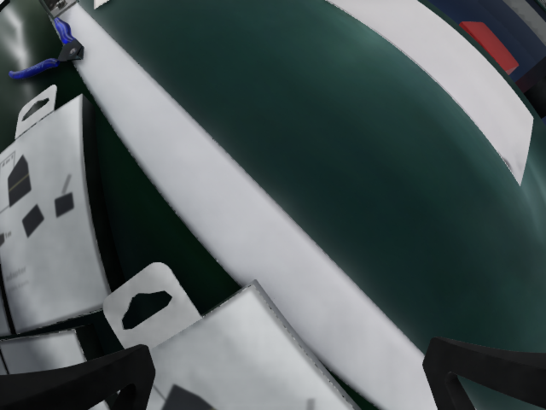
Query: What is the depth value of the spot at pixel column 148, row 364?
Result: Roughly 2.6 in.
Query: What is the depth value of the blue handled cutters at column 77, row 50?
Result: Roughly 5.4 in.
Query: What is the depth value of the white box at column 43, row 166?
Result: Roughly 4.2 in.
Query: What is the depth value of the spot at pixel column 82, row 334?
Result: Roughly 3.7 in.
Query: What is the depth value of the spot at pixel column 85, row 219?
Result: Roughly 4.0 in.
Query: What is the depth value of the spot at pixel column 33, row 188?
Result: Roughly 4.1 in.
